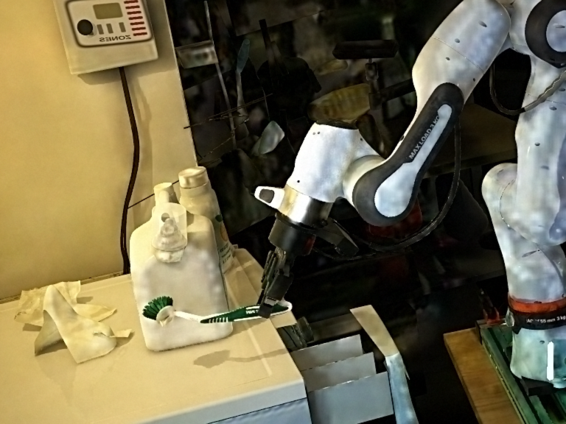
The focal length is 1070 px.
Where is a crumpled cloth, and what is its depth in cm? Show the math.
Position in the image: (67, 320)
Edge pixels: (48, 285), (93, 358)
Apparent size = sqrt((93 - 48)^2 + (358 - 285)^2) = 86 px
Actual size ≈ 15.9 cm
Depth = focal length * actual size / apparent size = 1070 * 15.9 / 86 = 197.8 cm
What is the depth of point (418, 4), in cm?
342.3
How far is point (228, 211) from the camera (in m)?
2.719
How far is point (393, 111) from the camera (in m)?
3.509
